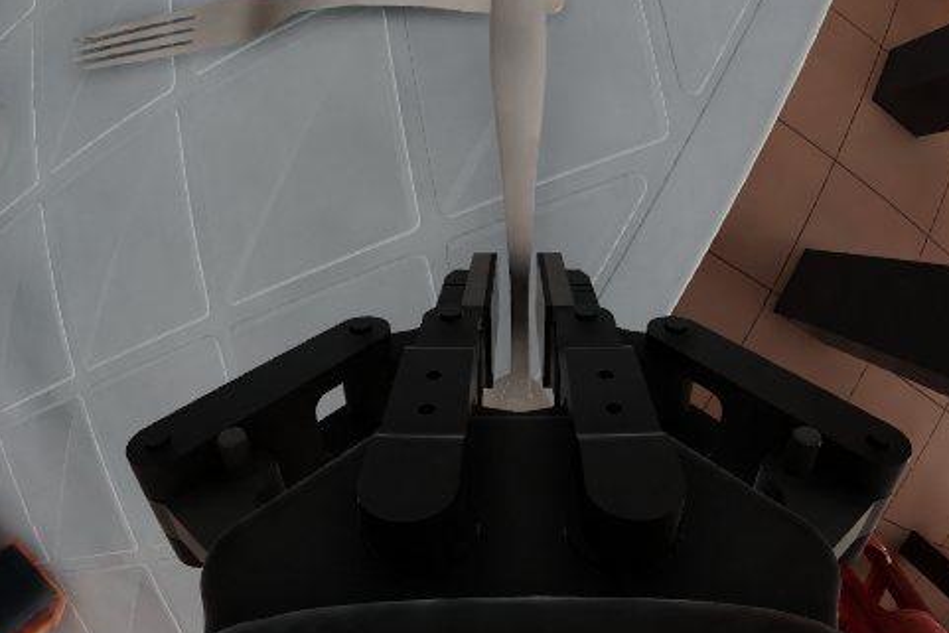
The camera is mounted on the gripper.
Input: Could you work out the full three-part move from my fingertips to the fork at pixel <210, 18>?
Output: left: 0.148 meters; up: 0.093 meters; forward: 0.113 meters
